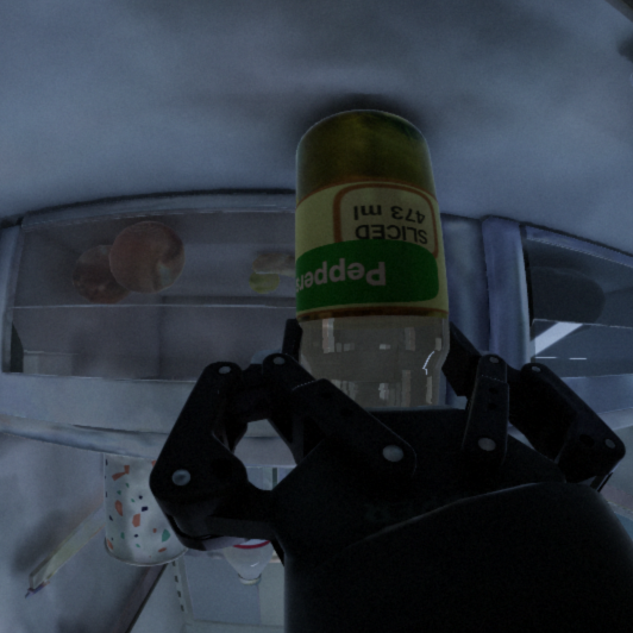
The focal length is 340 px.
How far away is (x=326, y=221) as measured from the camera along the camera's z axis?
13.4 cm

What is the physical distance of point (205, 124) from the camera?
0.153m

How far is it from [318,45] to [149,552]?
366 millimetres

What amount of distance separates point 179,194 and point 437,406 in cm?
23.0

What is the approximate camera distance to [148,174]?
197 mm

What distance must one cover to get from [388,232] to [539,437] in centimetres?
10.0

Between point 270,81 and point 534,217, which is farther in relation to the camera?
point 534,217

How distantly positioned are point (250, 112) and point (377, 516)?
175 mm

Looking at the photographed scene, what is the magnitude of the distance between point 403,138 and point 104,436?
0.904 feet

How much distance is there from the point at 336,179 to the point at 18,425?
12.47 inches

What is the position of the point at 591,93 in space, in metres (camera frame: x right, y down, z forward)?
(0.126, -0.107, 0.095)

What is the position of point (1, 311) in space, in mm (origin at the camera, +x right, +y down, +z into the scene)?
(-265, -11, 196)

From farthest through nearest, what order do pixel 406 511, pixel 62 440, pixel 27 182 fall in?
1. pixel 62 440
2. pixel 27 182
3. pixel 406 511

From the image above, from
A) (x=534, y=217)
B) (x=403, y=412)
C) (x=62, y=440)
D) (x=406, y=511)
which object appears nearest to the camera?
(x=406, y=511)

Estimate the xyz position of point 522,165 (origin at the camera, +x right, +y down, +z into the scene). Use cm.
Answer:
(12.9, -9.7, 17.1)

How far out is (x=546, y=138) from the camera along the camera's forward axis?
139 mm

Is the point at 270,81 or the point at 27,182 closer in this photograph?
the point at 270,81

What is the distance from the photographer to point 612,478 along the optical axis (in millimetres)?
374

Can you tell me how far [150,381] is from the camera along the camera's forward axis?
0.204 metres

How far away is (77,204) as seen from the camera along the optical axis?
0.727 ft

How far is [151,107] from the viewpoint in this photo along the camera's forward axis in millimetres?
133

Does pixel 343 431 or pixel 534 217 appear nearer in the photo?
pixel 343 431

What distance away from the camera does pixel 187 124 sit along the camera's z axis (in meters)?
0.151
